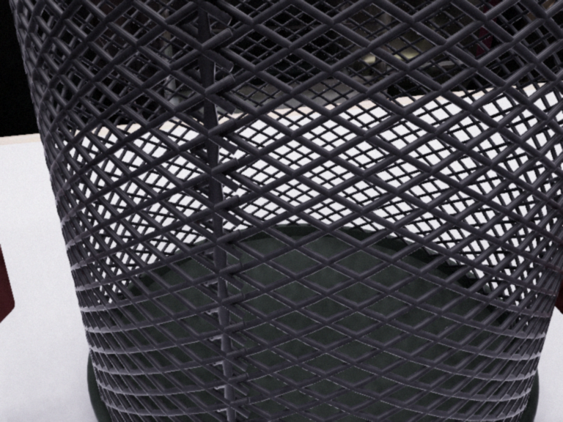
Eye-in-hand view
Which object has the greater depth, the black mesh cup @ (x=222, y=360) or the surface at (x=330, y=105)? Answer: surface at (x=330, y=105)
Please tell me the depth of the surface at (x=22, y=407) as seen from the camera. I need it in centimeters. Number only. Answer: 8.6
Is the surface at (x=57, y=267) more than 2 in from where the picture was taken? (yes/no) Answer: Yes
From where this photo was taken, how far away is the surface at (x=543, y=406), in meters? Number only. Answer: 0.085
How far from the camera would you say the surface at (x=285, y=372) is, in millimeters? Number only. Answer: 88
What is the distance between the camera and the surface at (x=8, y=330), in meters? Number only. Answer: 0.105
